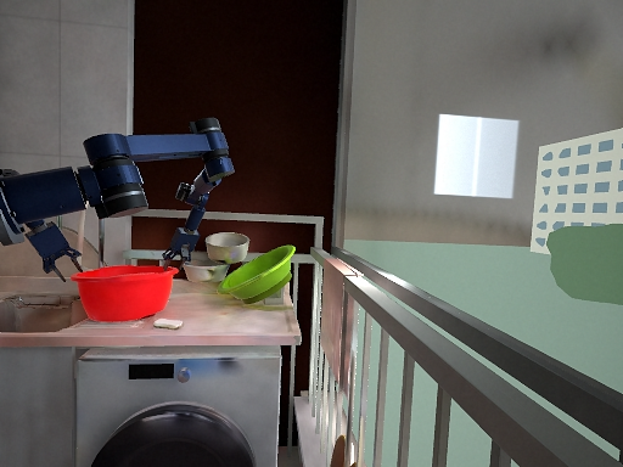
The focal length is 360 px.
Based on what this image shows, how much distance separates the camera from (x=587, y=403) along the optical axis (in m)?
0.40

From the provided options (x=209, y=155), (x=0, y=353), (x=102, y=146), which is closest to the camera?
(x=102, y=146)

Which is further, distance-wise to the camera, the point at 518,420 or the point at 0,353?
the point at 0,353

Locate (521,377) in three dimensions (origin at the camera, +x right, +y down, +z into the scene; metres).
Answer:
(0.295, 0.202, 0.505)

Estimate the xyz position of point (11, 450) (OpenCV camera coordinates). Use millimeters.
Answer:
(-889, 644, 1066)

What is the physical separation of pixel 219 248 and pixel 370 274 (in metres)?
0.72

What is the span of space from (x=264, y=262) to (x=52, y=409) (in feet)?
2.97

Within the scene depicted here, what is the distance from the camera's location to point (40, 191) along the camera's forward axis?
68.6 cm

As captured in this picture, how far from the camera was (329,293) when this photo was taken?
1.25m

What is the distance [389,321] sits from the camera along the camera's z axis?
673mm

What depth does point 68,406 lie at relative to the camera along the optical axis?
1078mm

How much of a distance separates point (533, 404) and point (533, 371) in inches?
5.20

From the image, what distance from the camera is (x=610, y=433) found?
376mm

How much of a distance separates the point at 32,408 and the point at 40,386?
0.231ft

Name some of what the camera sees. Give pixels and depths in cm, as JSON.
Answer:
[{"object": "green plastic basin", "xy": [252, 281], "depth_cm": 134.4}, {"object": "white bowl", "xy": [220, 243], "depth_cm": 176.8}, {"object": "red plastic basin", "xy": [132, 285], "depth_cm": 119.8}]

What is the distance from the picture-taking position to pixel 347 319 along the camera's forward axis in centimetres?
116.1

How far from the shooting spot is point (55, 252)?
3.728 feet

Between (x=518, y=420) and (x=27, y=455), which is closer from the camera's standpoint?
(x=518, y=420)
